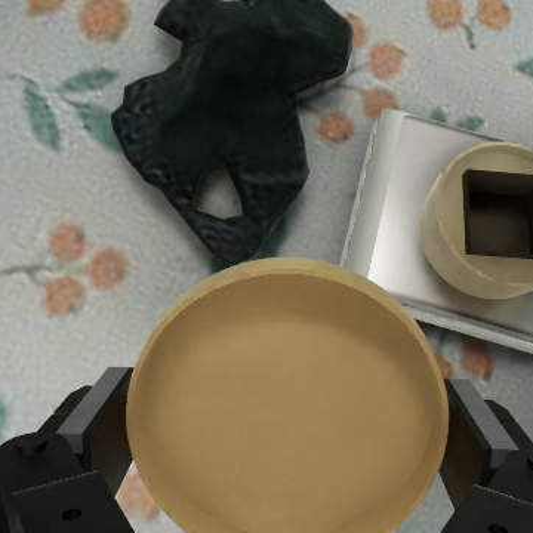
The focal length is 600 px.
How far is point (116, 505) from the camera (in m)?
0.081
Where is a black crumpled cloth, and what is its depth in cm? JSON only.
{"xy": [250, 96], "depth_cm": 30.6}
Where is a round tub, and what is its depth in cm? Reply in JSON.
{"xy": [507, 242], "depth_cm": 28.0}
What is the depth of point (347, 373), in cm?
14.3
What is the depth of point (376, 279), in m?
0.275
